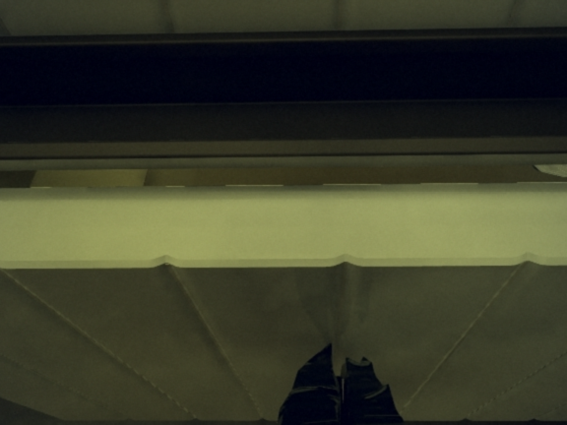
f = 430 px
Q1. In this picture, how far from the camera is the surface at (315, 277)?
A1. I'd estimate 0.070 meters.

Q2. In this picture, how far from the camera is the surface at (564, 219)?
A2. I'd estimate 0.068 meters.

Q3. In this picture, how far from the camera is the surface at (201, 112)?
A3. I'd estimate 0.083 meters.

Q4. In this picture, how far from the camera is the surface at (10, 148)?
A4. I'd estimate 0.070 meters.

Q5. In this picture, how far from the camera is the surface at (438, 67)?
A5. I'd estimate 0.075 meters.

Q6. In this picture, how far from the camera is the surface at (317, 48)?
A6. I'd estimate 0.072 meters.

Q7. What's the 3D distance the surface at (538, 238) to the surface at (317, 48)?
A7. Approximately 0.047 meters.

